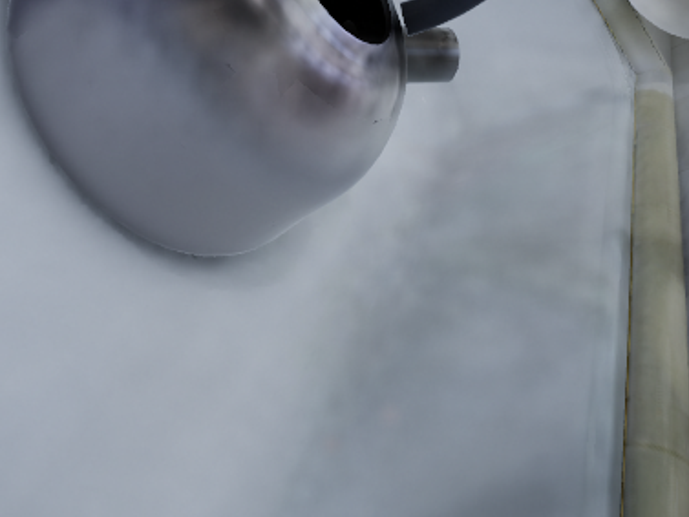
Q: Can you estimate how far the metal kettle @ (240,77) is from the spot at (150,101)? Report lengths in metres. Format: JSON
A: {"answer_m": 0.038}
Q: What's the distance from my viewpoint to the metal kettle @ (240,77)? Report lengths in metres. Format: JSON
A: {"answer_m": 0.305}
Q: How much distance lies between the spot at (552,344) and the spot at (243,357), point to point? Report lengths in metres. Format: JSON
A: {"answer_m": 0.152}
Q: Camera-to-spot at (295,126) range? Report lengths in metres. Format: JSON
A: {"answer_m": 0.322}
Q: Distance of the spot at (466,214) from the lens? Report lengths in metres. Format: JSON
A: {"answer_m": 0.508}
Q: Between the spot at (150,101) and the spot at (667,344), which is further from where the shot was taken? Format: JSON
A: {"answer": "spot at (667,344)"}
